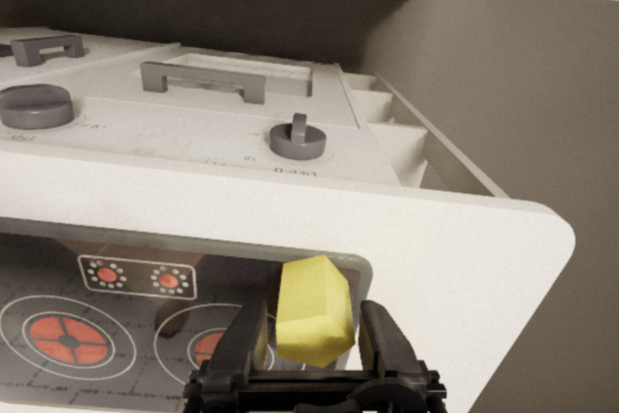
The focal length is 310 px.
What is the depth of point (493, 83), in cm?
67.1
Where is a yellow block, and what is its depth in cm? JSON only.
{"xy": [316, 291], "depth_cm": 15.4}
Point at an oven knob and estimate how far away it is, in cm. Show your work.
Position in the image: (40, 101)
Edges: (32, 84), (36, 129)
Size in pixels = sqrt((36 - 32)^2 + (129 - 84)^2) = 45 px
Physical size: about 3.0 cm
Distance = focal length * physical size / size in pixels = 310 * 3.0 / 45 = 20.7 cm
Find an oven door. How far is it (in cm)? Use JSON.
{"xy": [312, 94], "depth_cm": 37.5}
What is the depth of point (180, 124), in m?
0.237
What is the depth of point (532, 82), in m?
0.669
